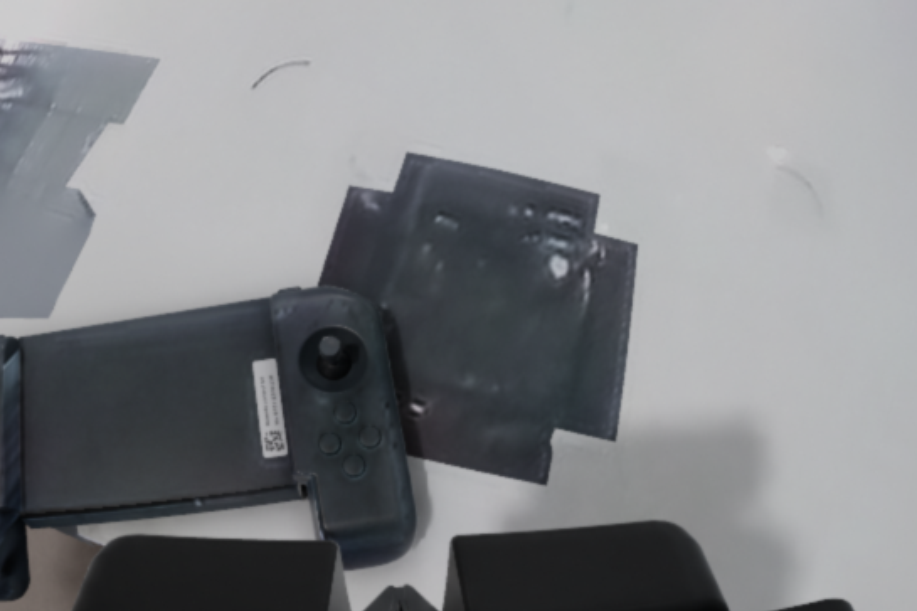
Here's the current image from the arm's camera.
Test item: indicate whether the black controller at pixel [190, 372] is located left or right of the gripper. left
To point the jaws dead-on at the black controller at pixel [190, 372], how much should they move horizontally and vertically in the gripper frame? left by 3.5 inches, down by 1.2 inches
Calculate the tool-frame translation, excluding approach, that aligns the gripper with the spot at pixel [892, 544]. right by 9.9 inches, down by 4.1 inches
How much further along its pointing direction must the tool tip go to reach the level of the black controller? 5.7 inches
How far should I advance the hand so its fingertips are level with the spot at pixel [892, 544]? 3.1 inches
